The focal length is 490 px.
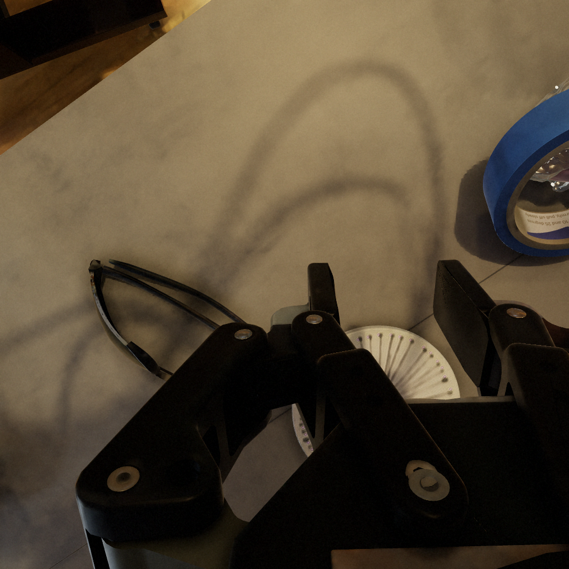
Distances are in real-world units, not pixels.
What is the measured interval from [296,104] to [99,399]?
214 mm

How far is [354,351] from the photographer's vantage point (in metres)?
0.10

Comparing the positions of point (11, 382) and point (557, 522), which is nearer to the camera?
point (557, 522)

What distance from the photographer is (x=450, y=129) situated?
283 mm

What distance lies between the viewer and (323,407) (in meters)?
0.10

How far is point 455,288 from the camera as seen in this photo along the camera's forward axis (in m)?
0.15

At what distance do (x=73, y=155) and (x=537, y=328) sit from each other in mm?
259

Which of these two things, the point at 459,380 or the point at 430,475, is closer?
the point at 430,475

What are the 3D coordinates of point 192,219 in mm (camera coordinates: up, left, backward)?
(39, 54, -287)

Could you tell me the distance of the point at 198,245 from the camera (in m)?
0.29

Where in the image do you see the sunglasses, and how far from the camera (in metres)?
[143,357], 0.259 metres

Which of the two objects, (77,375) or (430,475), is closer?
(430,475)

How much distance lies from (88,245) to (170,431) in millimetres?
226

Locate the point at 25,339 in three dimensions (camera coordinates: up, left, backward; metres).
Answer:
(-0.033, 0.157, -0.295)

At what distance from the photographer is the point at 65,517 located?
0.31 meters

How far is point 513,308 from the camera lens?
0.13 m

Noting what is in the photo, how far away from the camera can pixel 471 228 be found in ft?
0.96

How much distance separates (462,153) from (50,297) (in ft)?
0.85
